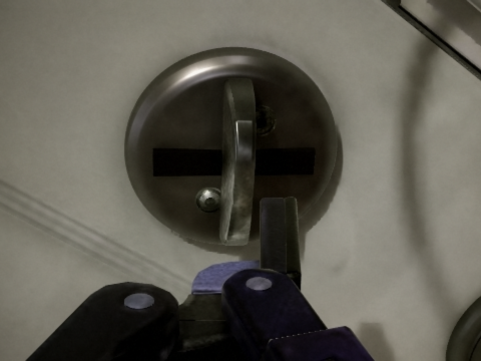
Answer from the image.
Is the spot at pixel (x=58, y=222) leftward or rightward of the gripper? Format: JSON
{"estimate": "left"}
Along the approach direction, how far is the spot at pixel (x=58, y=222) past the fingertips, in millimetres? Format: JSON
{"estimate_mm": 64}
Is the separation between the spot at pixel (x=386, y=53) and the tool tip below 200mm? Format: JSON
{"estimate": true}
